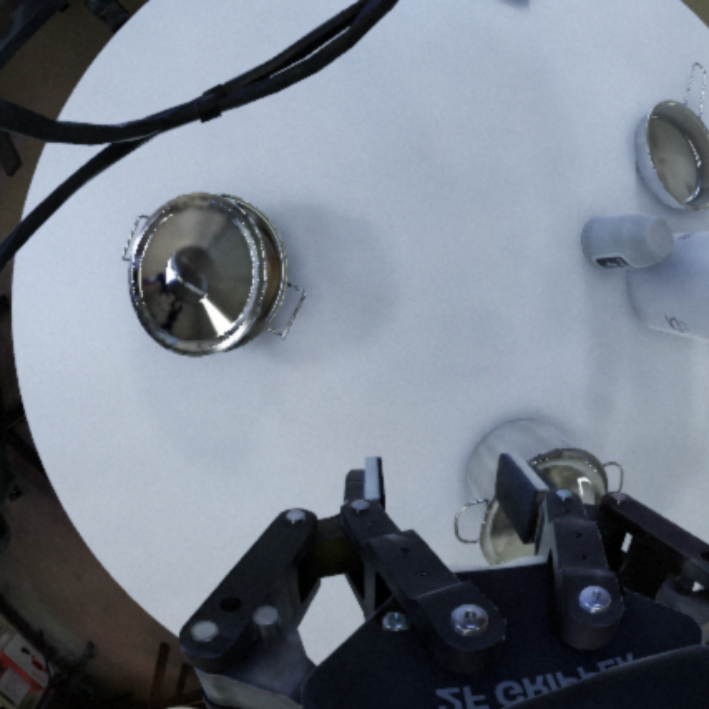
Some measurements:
Prompt: The silver lid at [215, 248] is how far from the camera?
Response: 0.224 m.

Prompt: Camera-to-grey cylinder at [625, 231] range?
Response: 0.221 m.

Prompt: Tell me how far it is between the small silver pan at [688, 173] and the point at [253, 160].
Response: 0.374 m.

